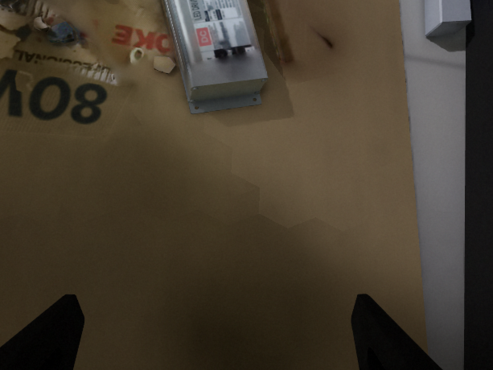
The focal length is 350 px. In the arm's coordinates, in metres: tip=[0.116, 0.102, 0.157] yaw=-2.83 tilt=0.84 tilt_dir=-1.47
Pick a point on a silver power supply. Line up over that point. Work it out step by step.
Silver power supply: at (213, 80)
Going straight down, the gripper lands at: (178, 277)
Gap right in the picture ≈ 0.023 m
Gap up in the picture ≈ 0.182 m
Picture right, in the arm's axes = (cos(yaw), sin(yaw)) = (cos(-2.83), sin(-2.83)) = (-0.952, -0.307)
Picture up, in the arm's axes = (-sin(yaw), cos(yaw)) = (0.307, -0.952)
Move = gap right × picture right + gap up × picture up = 0.023 × (-0.952, -0.307) + 0.182 × (0.307, -0.952) = (0.034, -0.180) m
New position = tip + move = (0.116, 0.102) + (0.034, -0.180) = (0.150, -0.078) m
Distance to move = √(0.034² + (-0.180)²) = 0.183 m
Lined up before moving (within 0.02 m)? 0.183 ≥ 0.02, so no
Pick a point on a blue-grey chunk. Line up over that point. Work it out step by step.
Blue-grey chunk: at (67, 35)
Going straight down, the gripper lands at: (178, 277)
Gap right in the picture ≈ -0.117 m
Gap up in the picture ≈ 0.229 m
Picture right, in the arm's axes = (cos(yaw), sin(yaw)) = (cos(-2.83), sin(-2.83)) = (-0.952, -0.307)
Picture up, in the arm's axes = (-sin(yaw), cos(yaw)) = (0.307, -0.952)
Move = gap right × picture right + gap up × picture up = -0.117 × (-0.952, -0.307) + 0.229 × (0.307, -0.952) = (0.182, -0.182) m
New position = tip + move = (0.116, 0.102) + (0.182, -0.182) = (0.298, -0.080) m
Distance to move = √(0.182² + (-0.182)²) = 0.257 m
Lined up before moving (within 0.02 m)? 0.257 ≥ 0.02, so no
